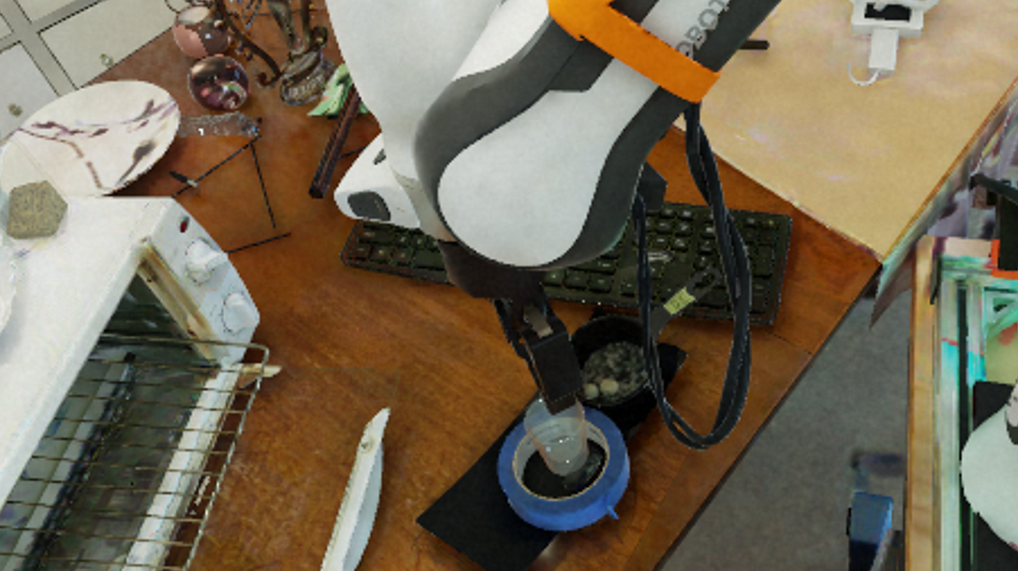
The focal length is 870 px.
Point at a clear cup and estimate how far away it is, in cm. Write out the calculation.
Pixel: (560, 447)
Opposite edges: (530, 439), (586, 432)
Size in the image = sqrt((586 - 530)^2 + (439 - 432)^2) = 56 px
Actual size: about 4.6 cm
Depth = focal length * actual size / size in the image = 870 * 4.6 / 56 = 71.5 cm
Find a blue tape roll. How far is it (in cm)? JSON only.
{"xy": [569, 511], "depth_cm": 68.5}
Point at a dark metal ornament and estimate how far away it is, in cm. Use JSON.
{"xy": [303, 71], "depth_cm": 108.2}
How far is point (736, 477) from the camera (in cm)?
155.8
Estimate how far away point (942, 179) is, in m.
0.901
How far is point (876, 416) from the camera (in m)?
1.598
